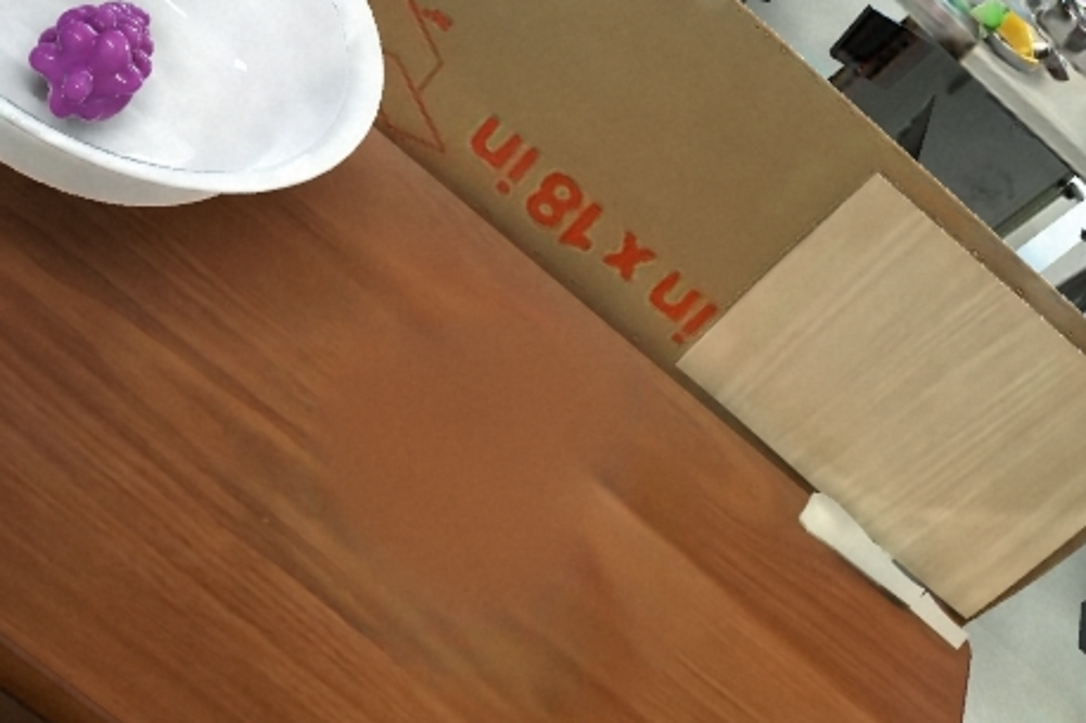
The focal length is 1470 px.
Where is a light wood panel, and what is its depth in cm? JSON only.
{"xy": [914, 423], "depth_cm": 76.2}
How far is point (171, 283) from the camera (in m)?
0.604
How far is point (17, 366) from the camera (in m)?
0.540
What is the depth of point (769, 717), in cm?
67.1
